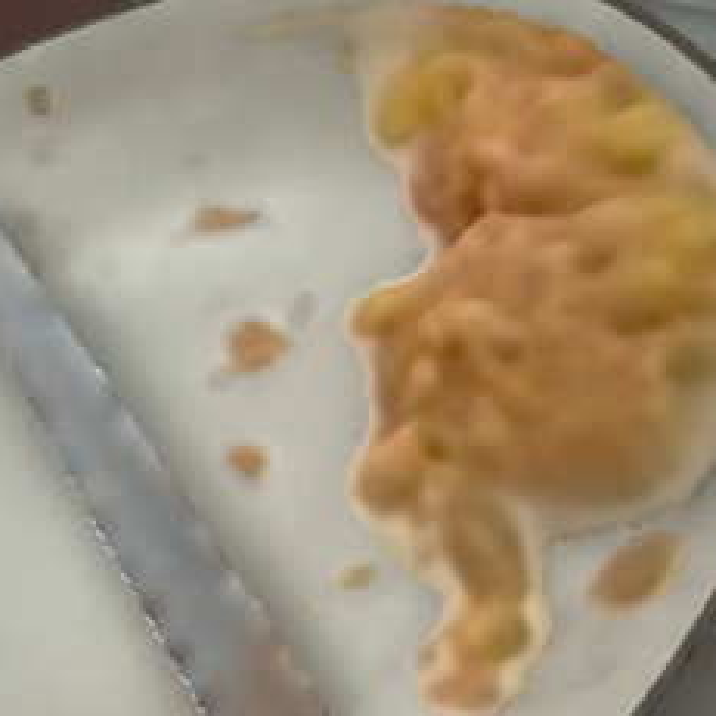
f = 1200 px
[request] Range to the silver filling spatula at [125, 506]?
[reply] 203 millimetres
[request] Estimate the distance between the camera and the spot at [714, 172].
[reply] 201 millimetres
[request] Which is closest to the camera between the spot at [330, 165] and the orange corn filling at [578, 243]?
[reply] the orange corn filling at [578, 243]
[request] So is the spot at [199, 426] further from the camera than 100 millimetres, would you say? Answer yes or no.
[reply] yes
